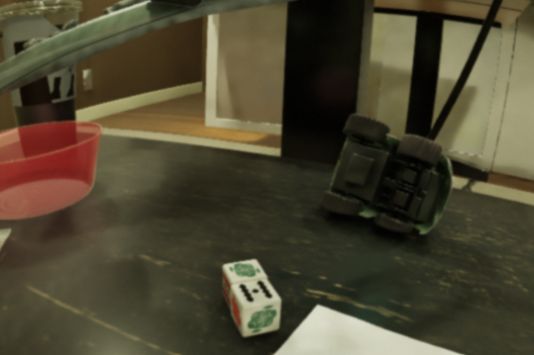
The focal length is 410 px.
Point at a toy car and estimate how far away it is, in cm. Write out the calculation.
Position in the image: (403, 197)
Edge pixels: (338, 160), (450, 196)
Size in pixels = √((450 − 338)² + (196 − 160)²) = 118 px
Real size ≈ 7.4 cm
Depth = focal length × real size / size in pixels = 410 × 7.4 / 118 = 25.7 cm
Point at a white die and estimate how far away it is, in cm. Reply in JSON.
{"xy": [251, 305], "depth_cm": 14.9}
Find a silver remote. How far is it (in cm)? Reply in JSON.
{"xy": [45, 59], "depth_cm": 13.1}
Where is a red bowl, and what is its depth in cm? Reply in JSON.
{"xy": [5, 159], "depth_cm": 28.1}
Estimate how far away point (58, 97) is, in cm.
32.5
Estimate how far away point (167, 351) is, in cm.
14.7
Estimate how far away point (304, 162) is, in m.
0.373
